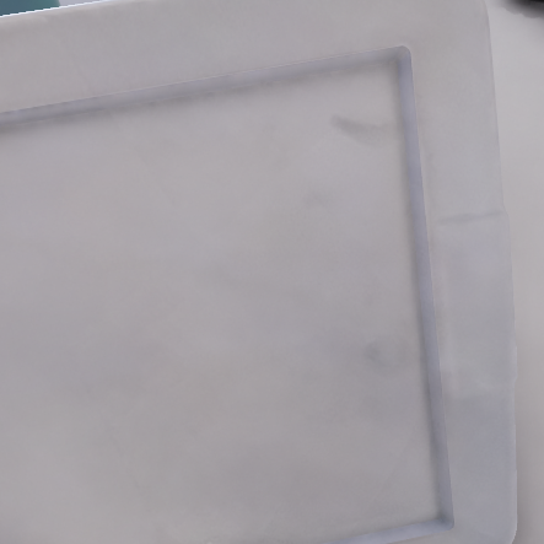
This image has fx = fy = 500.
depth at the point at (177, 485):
16.4 cm
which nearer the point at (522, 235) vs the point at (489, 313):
The point at (489, 313)
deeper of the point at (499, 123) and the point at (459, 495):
The point at (499, 123)
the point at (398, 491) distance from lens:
17.5 cm
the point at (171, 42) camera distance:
16.0 cm
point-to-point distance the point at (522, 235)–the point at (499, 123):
8.5 cm
